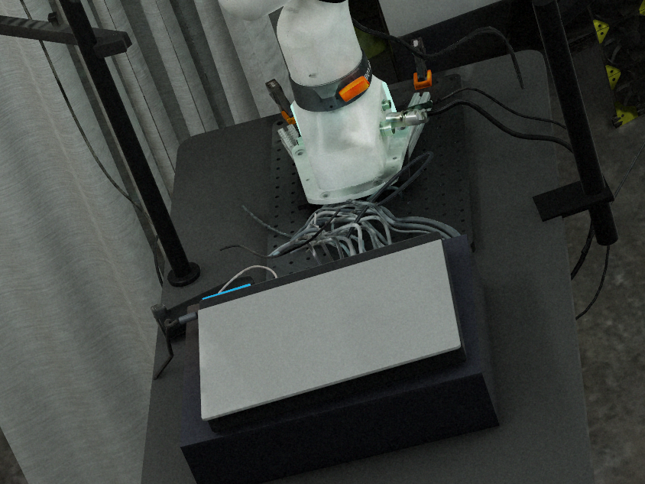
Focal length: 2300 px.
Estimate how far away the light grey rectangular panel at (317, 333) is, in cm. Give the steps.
Actual size ≈ 34.3 cm
Edges: (200, 367), (454, 295)
Apparent size = sqrt((454 - 200)^2 + (367 - 295)^2) = 264 px
Depth = focal length * actual size / apparent size = 2300 * 34.3 / 264 = 298.8 cm
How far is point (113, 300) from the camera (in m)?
4.117
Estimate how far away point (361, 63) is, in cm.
335.0
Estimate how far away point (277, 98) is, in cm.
362.8
